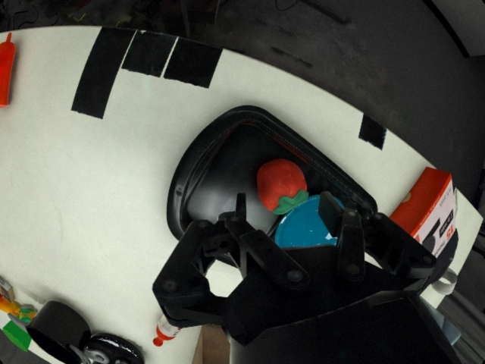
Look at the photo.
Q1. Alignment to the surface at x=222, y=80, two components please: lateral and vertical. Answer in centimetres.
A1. Left: 5.5cm, then up: 10.2cm.

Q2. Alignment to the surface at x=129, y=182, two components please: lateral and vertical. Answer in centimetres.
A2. Left: 15.8cm, then up: 0.2cm.

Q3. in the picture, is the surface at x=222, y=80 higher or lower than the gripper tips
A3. Higher.

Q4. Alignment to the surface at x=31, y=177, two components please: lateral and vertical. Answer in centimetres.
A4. Left: 32.0cm, then up: 1.8cm.

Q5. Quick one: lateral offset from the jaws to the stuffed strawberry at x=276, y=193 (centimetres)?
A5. Left: 0.3cm.

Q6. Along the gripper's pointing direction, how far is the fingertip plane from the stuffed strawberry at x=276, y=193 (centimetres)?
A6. 1.4cm.

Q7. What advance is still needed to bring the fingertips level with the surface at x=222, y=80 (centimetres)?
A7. 6.3cm.

